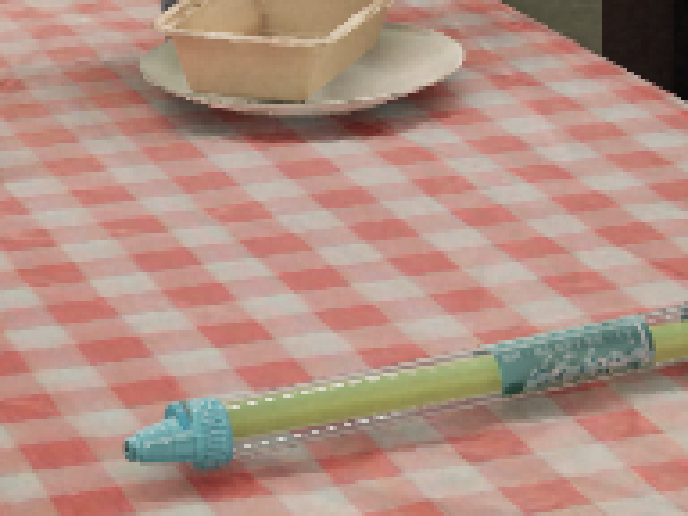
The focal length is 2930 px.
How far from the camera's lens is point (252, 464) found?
1300 mm

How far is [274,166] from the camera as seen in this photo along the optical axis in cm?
171.5

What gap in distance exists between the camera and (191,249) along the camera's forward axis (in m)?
1.579

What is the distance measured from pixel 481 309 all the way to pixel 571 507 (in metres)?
0.244

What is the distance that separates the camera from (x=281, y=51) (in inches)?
69.63

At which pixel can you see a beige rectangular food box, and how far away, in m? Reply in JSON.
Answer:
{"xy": [252, 5], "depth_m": 1.923}

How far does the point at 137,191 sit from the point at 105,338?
23.7 cm

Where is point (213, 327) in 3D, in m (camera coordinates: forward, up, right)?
(1.464, -0.035, -0.065)

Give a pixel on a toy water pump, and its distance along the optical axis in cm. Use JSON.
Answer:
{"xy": [668, 331], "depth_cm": 137.2}

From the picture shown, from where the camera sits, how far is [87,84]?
1.895 m

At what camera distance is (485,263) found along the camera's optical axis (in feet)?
5.065

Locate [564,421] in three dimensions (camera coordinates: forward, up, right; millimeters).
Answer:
(1338, -74, 100)

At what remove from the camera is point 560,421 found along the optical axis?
1338 millimetres

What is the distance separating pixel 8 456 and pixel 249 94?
524 millimetres

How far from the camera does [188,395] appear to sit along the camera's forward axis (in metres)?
1.378
